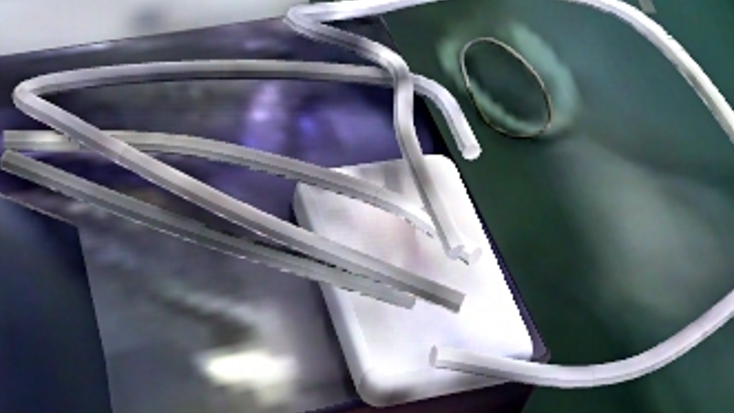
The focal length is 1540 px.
Question: Estimate depth: the spot at <368, 98>.
Answer: Close to 38.7 cm.

Question: Report the point-to-point distance between the spot at <60, 204> and the cable seen at <290, 257>.
Answer: Roughly 6.0 cm in a straight line.

Question: Please give distance of the spot at <653, 73> from the spot at <63, 343>.
Answer: My estimate is 26.3 cm.

Question: Length of the straight line joining the spot at <284, 266> and the spot at <36, 36>?
Answer: Around 14.4 cm, point to point.

Question: What depth would a depth sensor at the camera report for the cable seen at <290, 257>?
Answer: Looks like 32.4 cm.

Question: what is distance between the spot at <368, 98> and the spot at <98, 166>
Answer: Straight line: 7.1 cm.

Question: What depth does the camera see the spot at <284, 266> at?
Answer: Depth: 32.4 cm.

